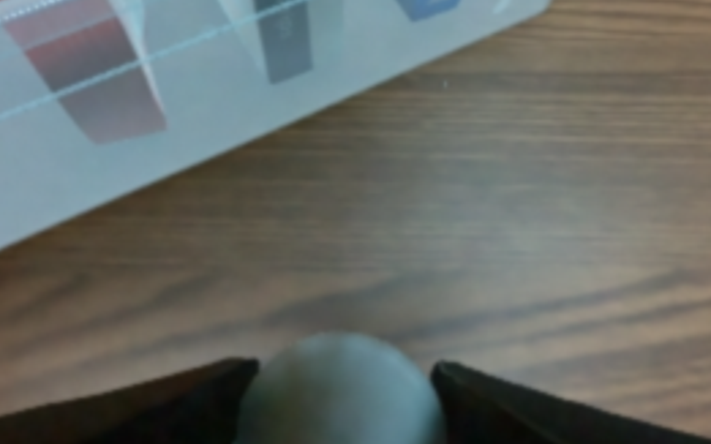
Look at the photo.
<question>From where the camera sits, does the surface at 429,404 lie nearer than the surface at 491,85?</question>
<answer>yes</answer>
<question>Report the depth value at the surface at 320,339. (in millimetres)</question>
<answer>approximately 73 millimetres</answer>
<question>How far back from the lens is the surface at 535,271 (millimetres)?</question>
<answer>approximately 192 millimetres</answer>
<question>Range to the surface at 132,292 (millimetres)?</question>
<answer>approximately 186 millimetres</answer>
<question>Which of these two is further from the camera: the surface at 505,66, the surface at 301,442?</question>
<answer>the surface at 505,66</answer>
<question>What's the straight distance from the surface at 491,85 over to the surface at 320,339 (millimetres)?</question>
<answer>approximately 179 millimetres</answer>
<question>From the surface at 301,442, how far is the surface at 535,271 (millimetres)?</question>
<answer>approximately 146 millimetres</answer>
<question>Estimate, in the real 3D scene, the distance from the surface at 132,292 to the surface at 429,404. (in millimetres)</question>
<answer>approximately 149 millimetres</answer>
